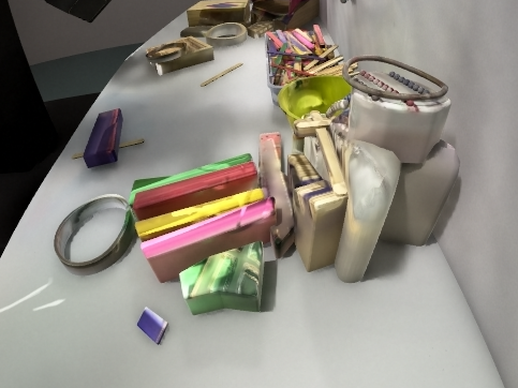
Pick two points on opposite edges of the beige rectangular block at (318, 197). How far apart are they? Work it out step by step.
Physical size ≈ 13.6 cm
Opposite edges: (310, 111), (325, 266)
Apparent size = sqrt((325 - 310)^2 + (266 - 111)^2) = 156 px
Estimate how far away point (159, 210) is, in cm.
28.8
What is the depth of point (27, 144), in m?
0.59
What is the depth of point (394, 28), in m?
0.32
